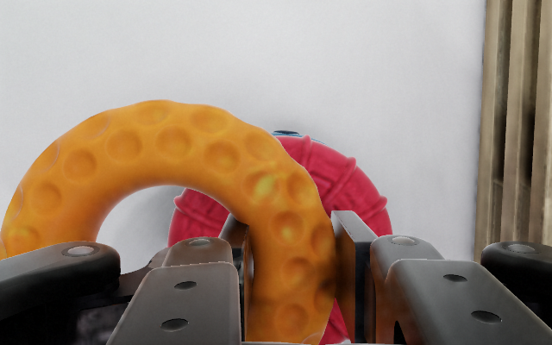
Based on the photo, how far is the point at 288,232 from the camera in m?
0.10

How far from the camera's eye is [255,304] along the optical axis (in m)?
0.11

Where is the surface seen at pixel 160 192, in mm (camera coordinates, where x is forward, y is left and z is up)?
(216, 59, -10)

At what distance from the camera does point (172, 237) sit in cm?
16.7

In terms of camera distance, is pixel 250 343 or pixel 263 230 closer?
pixel 250 343

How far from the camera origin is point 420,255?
6.9 cm

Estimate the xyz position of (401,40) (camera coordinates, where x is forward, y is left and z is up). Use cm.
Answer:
(21.6, -6.4, 6.7)

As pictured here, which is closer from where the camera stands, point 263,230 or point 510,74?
point 263,230

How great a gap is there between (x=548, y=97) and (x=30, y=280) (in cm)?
18.4

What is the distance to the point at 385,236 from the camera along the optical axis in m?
0.08

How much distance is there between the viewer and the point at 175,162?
0.330 feet

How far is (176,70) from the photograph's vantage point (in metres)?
0.21

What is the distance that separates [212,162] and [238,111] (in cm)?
11.7

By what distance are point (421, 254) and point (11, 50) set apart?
0.724 ft

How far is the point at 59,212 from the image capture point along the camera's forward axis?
0.10 meters

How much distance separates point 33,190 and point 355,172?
112 mm

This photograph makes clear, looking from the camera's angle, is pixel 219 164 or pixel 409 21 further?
pixel 409 21
